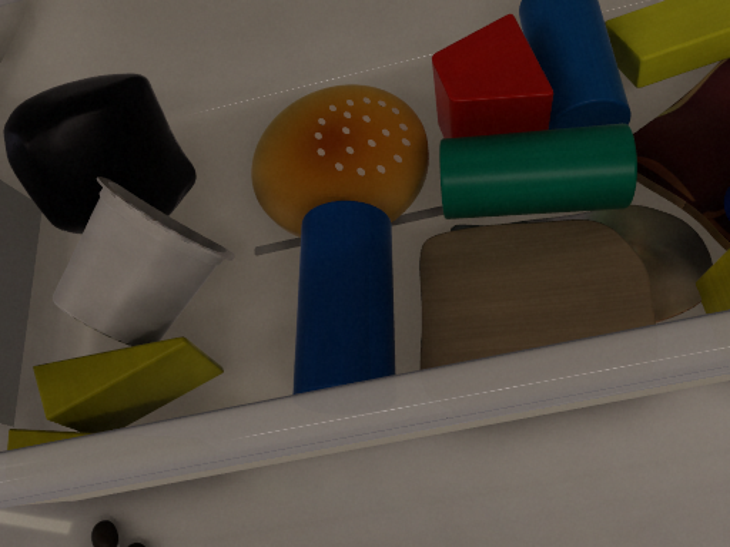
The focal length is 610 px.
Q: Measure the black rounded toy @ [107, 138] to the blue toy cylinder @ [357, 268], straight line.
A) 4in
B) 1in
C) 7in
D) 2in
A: A) 4in
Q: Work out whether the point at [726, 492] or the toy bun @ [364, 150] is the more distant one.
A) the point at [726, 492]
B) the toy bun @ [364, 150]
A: B) the toy bun @ [364, 150]
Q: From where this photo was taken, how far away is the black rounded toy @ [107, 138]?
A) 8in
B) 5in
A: A) 8in
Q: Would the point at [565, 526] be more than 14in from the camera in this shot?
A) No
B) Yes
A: A) No
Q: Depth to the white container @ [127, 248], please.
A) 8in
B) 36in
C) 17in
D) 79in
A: A) 8in
